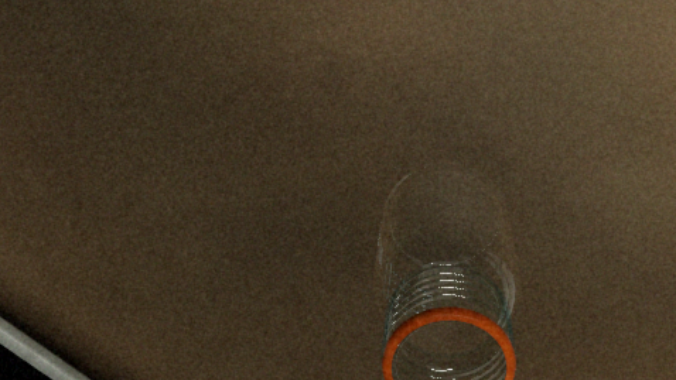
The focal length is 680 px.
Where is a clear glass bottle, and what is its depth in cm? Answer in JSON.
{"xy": [461, 300], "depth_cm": 21.4}
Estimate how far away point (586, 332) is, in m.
0.33
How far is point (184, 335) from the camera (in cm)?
32.9
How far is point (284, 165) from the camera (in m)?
0.30
